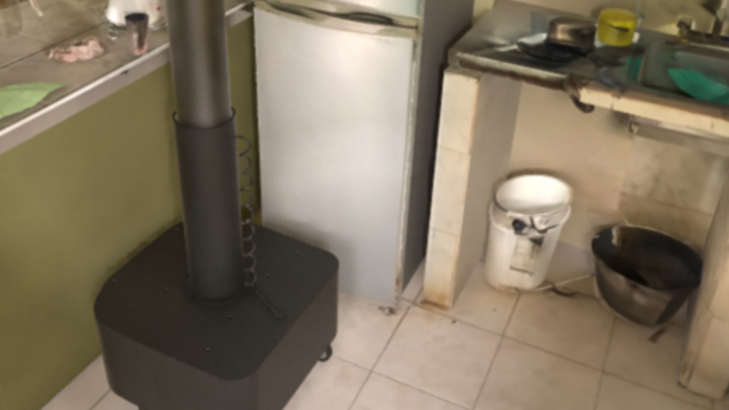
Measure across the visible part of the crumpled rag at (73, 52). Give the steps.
Actual span ~ 14.0 cm
Opposite edges: (54, 58), (104, 43)
Apparent span = sqrt((104 - 54)**2 + (58 - 43)**2) = 52 px
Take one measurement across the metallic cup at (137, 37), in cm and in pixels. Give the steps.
Actual span ~ 11.7 cm
Opposite edges: (137, 13), (137, 55)
Apparent span = 55 - 13 = 42 px
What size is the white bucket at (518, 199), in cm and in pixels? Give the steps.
Actual span ~ 45.7 cm
Opposite edges: (507, 291), (539, 175)
Apparent span = sqrt((539 - 507)**2 + (291 - 175)**2) = 120 px
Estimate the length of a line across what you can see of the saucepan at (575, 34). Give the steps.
Actual span ~ 14.5 cm
Opposite edges: (547, 33), (595, 36)
Apparent span = sqrt((595 - 547)**2 + (36 - 33)**2) = 48 px
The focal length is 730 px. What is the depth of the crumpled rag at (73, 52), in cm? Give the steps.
Depth = focal length * actual span / apparent span = 730 * 14.0 / 52 = 196.5 cm
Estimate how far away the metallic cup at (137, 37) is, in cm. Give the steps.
Depth = focal length * actual span / apparent span = 730 * 11.7 / 42 = 203.4 cm
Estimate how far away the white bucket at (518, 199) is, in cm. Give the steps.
Depth = focal length * actual span / apparent span = 730 * 45.7 / 120 = 278.0 cm
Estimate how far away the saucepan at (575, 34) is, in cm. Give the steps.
Depth = focal length * actual span / apparent span = 730 * 14.5 / 48 = 220.5 cm
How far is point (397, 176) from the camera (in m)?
2.387
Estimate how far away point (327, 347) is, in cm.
234.5
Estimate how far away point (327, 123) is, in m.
2.374
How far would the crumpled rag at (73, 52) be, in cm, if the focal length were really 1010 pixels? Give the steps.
Depth = focal length * actual span / apparent span = 1010 * 14.0 / 52 = 271.9 cm
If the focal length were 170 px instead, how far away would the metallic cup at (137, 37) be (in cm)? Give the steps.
Depth = focal length * actual span / apparent span = 170 * 11.7 / 42 = 47.4 cm
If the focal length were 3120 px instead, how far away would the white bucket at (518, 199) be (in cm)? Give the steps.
Depth = focal length * actual span / apparent span = 3120 * 45.7 / 120 = 1188.2 cm
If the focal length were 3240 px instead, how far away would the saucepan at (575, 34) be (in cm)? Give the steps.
Depth = focal length * actual span / apparent span = 3240 * 14.5 / 48 = 978.8 cm
